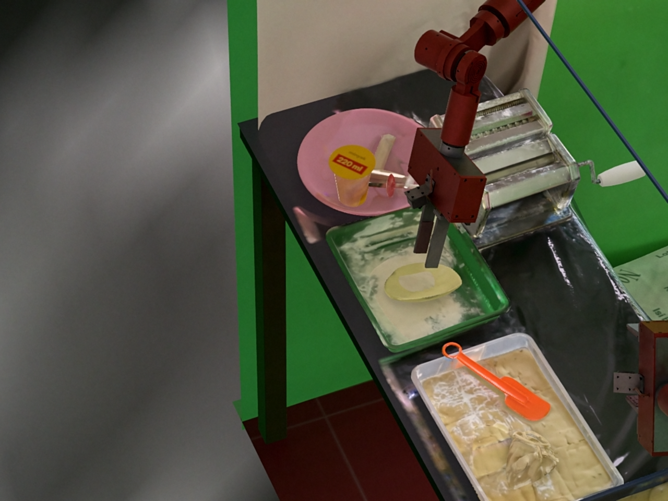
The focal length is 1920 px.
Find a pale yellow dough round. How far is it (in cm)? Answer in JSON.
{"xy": [446, 276], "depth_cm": 294.3}
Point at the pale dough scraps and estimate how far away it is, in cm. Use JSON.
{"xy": [532, 455], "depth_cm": 268.4}
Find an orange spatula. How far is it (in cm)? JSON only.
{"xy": [514, 396], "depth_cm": 276.4}
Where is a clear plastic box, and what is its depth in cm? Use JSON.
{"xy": [479, 349], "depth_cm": 282.1}
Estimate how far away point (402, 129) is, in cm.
314.0
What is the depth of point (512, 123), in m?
3.011
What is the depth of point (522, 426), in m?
2.739
